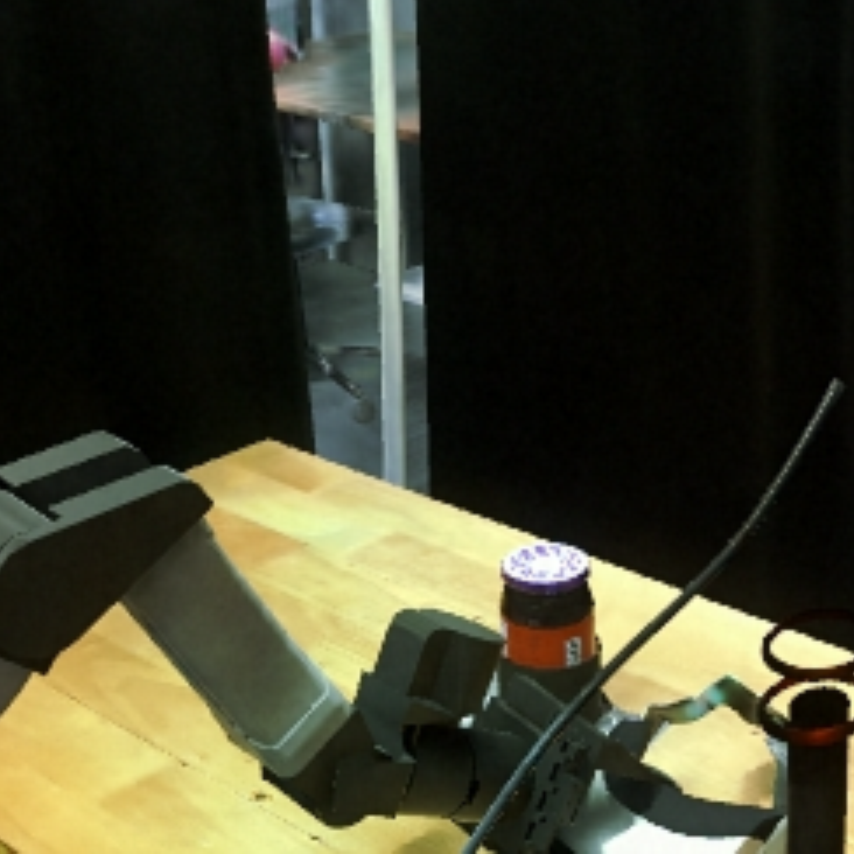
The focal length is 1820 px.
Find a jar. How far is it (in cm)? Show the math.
Location: (558, 631)
Opposite edges: (500, 624), (595, 624)
Size in the image = 595 − 500 = 95 px
Actual size ≈ 7.0 cm
Depth = focal length × actual size / size in the image = 1820 × 7.0 / 95 = 134.1 cm
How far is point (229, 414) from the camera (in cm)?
200.0
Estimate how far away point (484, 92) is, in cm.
186.2
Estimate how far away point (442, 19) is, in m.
1.833
